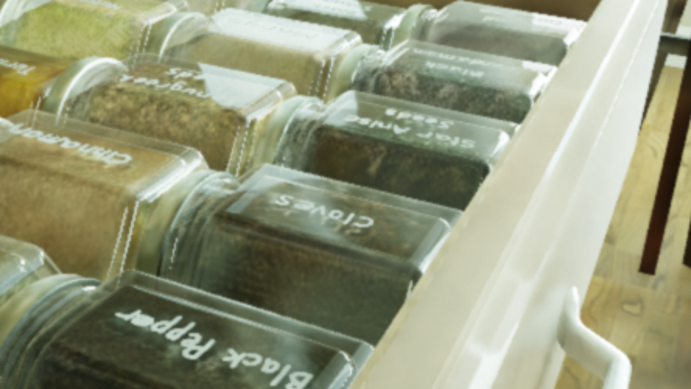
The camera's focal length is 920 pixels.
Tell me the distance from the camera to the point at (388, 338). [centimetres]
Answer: 21.4cm.
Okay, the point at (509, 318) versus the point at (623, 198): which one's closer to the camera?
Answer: The point at (509, 318).
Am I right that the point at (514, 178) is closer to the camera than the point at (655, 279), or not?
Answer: Yes.
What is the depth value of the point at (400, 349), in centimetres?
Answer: 16.5cm.
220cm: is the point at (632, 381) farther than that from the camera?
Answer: No.
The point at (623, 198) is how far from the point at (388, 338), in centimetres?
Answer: 203.8cm.
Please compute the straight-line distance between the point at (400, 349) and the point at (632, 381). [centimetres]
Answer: 148.5cm.
